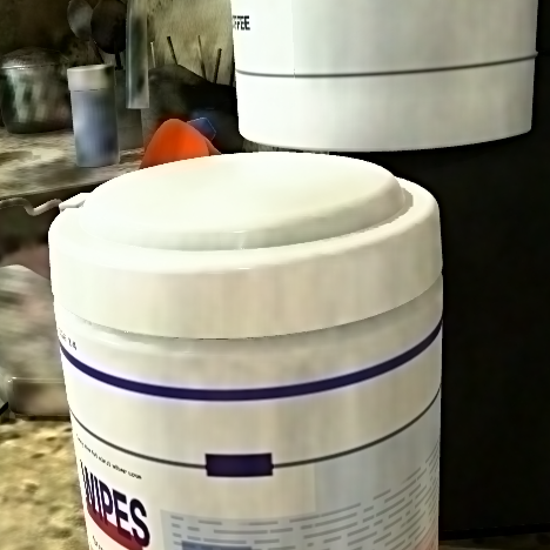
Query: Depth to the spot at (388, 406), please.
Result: 200 millimetres.
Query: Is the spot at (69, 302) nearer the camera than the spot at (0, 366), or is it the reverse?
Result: The spot at (69, 302).
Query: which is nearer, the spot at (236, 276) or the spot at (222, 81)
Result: The spot at (236, 276).
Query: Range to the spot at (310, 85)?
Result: 329 millimetres.
